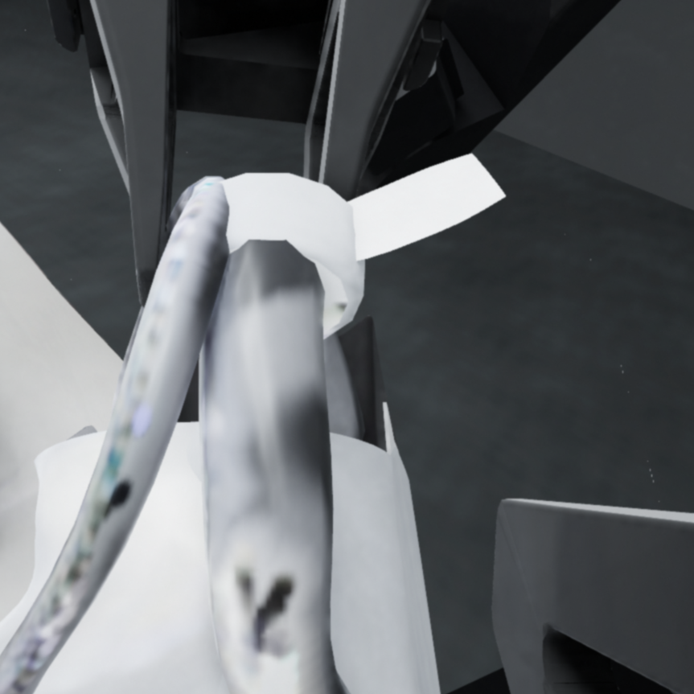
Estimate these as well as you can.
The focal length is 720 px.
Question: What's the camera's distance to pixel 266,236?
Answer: 0.100 metres

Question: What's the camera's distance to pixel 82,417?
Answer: 0.532 metres

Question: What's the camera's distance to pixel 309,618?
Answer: 0.090 metres

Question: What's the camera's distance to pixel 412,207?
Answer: 0.111 metres

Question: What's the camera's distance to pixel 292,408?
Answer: 0.089 metres

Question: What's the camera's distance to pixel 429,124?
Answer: 0.428 metres

